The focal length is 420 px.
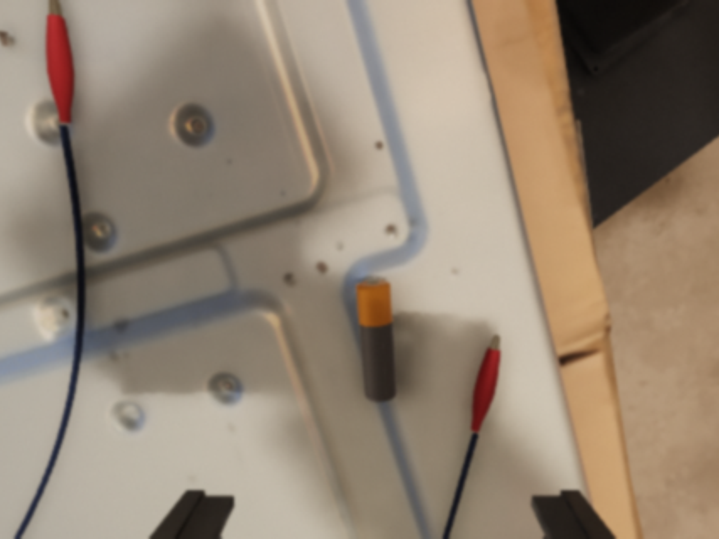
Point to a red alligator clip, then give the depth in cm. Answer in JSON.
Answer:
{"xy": [56, 42], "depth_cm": 16.2}

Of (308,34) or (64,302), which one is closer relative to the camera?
(308,34)

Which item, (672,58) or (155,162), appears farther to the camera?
(672,58)

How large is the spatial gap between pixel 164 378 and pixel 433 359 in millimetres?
119

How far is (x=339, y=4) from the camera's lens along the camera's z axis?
159 mm

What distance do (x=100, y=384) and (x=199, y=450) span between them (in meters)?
0.053

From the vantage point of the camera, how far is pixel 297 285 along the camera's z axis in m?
0.181

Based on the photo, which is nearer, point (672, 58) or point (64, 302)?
point (64, 302)

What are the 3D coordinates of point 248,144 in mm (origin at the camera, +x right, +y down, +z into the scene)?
(-44, -50, 169)

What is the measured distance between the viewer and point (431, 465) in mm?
188

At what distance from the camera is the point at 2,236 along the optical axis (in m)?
0.184

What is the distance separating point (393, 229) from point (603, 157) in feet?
2.023

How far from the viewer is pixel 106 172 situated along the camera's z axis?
6.89 inches

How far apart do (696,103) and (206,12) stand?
2.469ft

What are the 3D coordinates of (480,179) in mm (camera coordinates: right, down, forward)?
(48, -36, 163)

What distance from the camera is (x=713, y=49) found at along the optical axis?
1.973 feet

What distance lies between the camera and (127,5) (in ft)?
0.533

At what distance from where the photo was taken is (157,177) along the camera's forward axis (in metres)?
0.174
